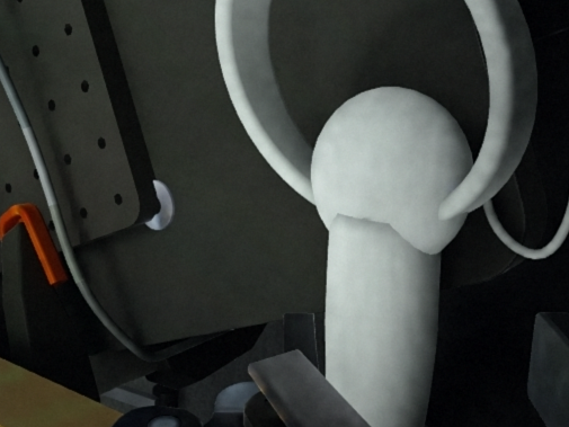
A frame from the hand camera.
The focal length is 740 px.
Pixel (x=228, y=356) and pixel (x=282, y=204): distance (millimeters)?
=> 148
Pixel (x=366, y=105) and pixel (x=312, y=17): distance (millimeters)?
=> 69
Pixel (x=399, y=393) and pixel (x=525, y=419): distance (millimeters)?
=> 1047
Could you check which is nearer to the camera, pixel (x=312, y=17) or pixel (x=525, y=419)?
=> pixel (x=312, y=17)
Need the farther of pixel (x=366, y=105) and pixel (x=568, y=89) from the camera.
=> pixel (x=568, y=89)
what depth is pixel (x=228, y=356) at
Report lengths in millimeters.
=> 405
